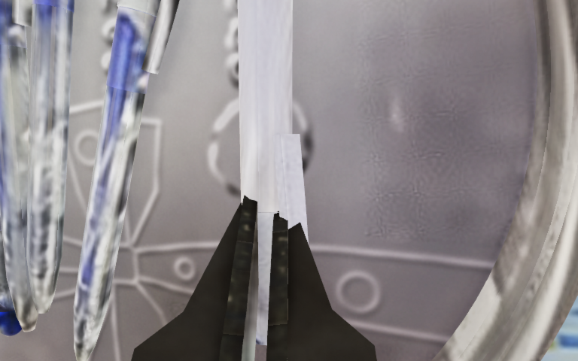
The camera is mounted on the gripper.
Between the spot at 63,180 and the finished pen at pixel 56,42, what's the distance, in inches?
Roughly 1.5 in.
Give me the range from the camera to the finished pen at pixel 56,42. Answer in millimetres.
Roughly 113 mm.
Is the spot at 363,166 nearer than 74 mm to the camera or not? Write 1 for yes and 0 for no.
0
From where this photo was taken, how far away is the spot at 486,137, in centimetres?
Roughly 9.7 cm.
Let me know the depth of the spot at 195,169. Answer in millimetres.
Roughly 117 mm.
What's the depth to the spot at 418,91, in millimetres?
Roughly 100 mm.
